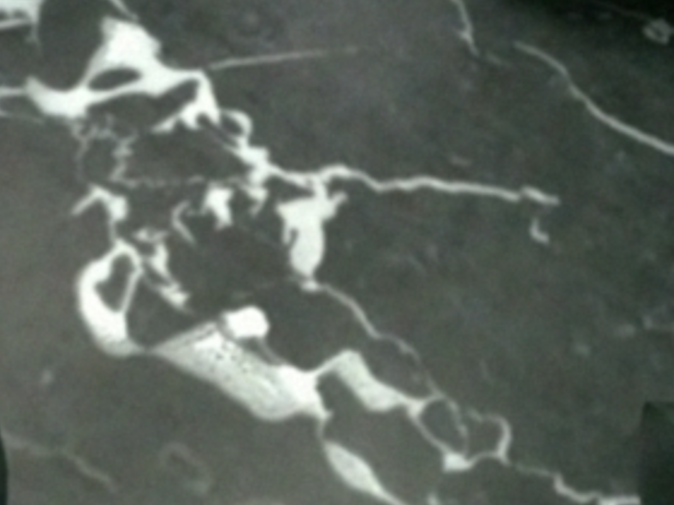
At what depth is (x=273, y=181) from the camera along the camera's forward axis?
28.6cm

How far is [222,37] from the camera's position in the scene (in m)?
0.302

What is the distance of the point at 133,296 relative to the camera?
272 millimetres

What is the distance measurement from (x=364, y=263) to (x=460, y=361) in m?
0.026

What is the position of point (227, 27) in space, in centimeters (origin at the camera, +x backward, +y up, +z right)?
(-30.3, 4.6, -2.2)

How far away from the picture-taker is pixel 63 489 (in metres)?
0.253

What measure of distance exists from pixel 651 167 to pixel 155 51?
3.95 inches

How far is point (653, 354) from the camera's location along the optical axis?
27.3 centimetres

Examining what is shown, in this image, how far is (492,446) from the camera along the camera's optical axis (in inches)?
10.32

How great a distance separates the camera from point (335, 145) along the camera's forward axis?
0.954ft

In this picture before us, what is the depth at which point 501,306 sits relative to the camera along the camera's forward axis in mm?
276

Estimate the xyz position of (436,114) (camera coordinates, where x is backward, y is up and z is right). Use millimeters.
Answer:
(-296, 27, 20)

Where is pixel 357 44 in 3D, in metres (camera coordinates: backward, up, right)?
(-0.303, 0.042, 0.004)

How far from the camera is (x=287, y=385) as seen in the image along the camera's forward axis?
0.869 ft
